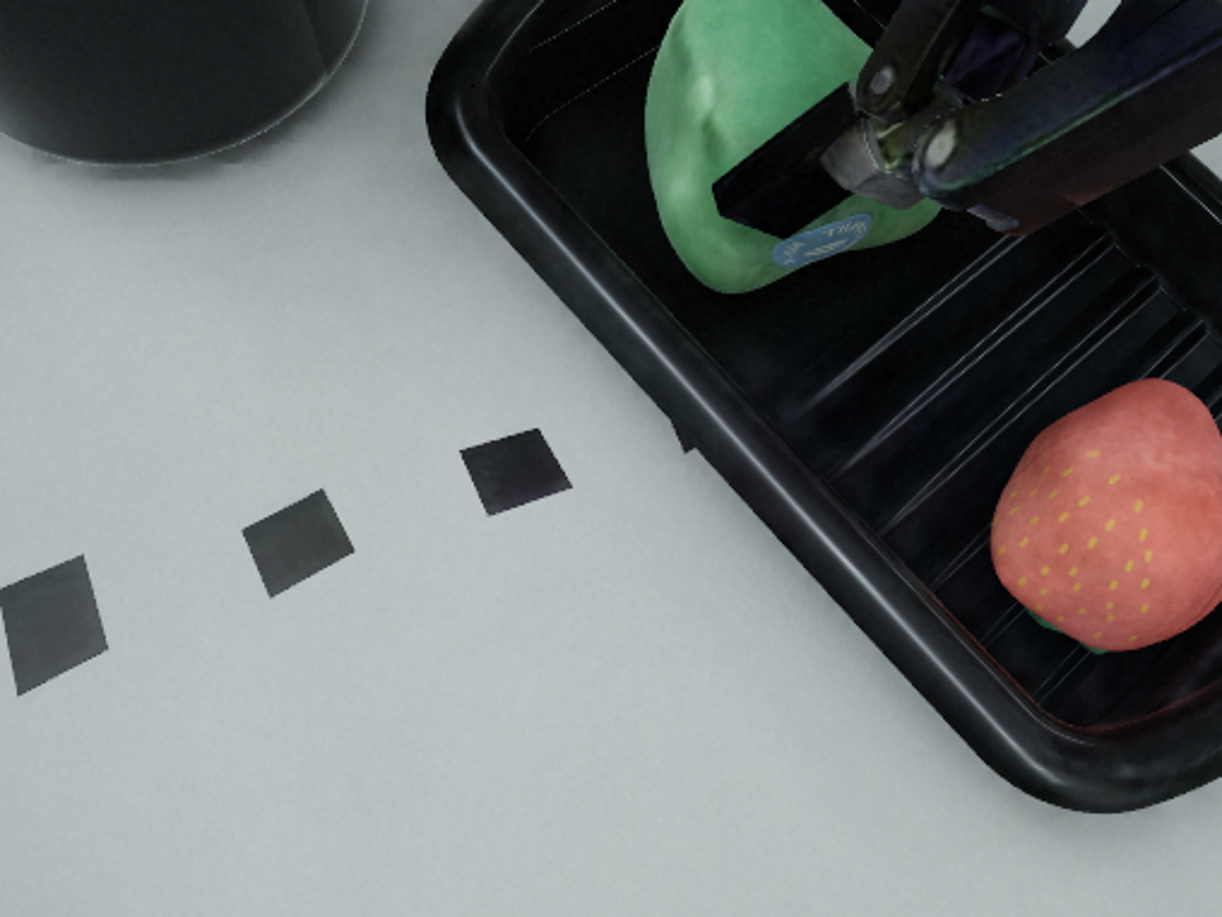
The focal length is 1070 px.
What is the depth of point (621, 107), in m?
0.290
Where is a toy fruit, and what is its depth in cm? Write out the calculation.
Position in the image: (1071, 537)
Edges: (1065, 416), (1174, 635)
Size in the image = sqrt((1174 - 1065)^2 + (635 - 416)^2) = 245 px
True size: about 5.1 cm
Depth = focal length * true size / size in the image = 1070 * 5.1 / 245 = 22.3 cm
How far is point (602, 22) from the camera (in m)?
0.276
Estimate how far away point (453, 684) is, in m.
0.234
